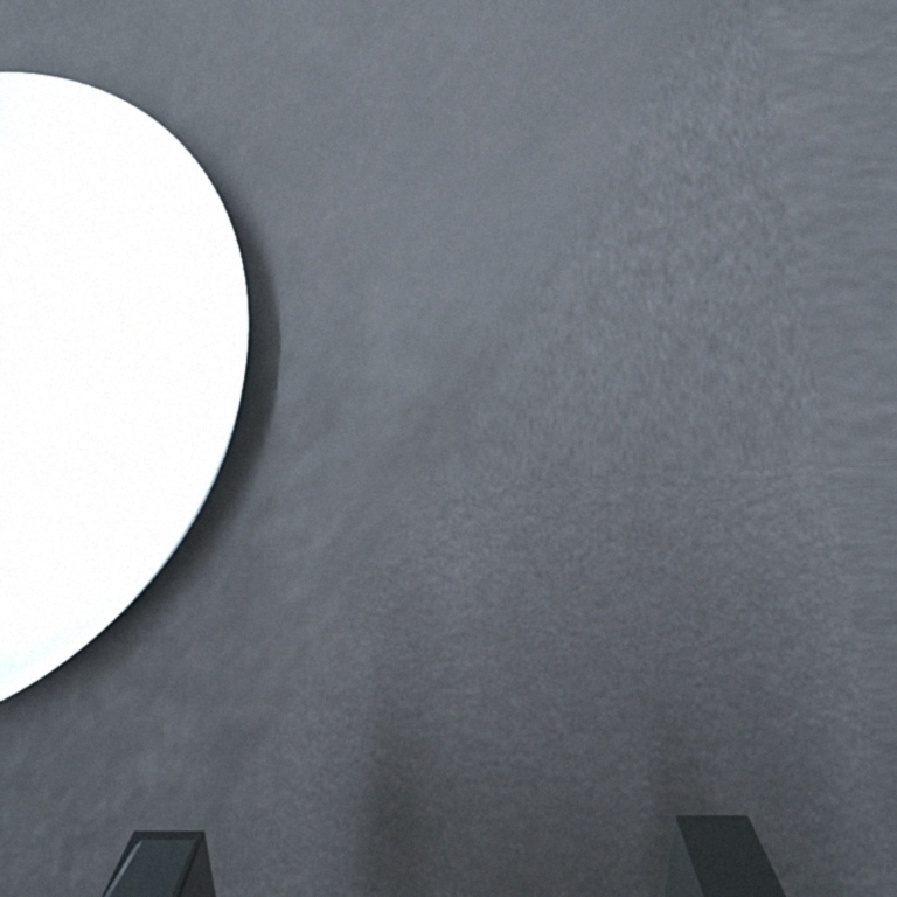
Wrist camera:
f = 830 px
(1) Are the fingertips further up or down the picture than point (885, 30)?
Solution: In the picture, the fingertips appear further down.
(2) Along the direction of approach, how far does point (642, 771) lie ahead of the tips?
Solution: The forward distance from the fingertips along the approach axis to point (642, 771) is 2.4 inches.
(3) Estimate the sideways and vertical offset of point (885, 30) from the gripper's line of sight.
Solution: To aim the arm at point (885, 30), jog it 5.0 inches right and 3.1 inches up.
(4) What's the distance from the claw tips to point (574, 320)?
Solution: Point (574, 320) is located 5.9 inches from the end effector's fingertips.
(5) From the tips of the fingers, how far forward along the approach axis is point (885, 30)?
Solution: Depth-wise, along the approach, point (885, 30) lies in front of the fingers by 7.7 inches.
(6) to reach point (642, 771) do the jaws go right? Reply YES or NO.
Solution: YES
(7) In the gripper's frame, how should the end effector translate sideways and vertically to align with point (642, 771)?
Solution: The sideways and vertical offset from the gripper's axis to point (642, 771) is 1.8 inches right and 2.6 inches down.
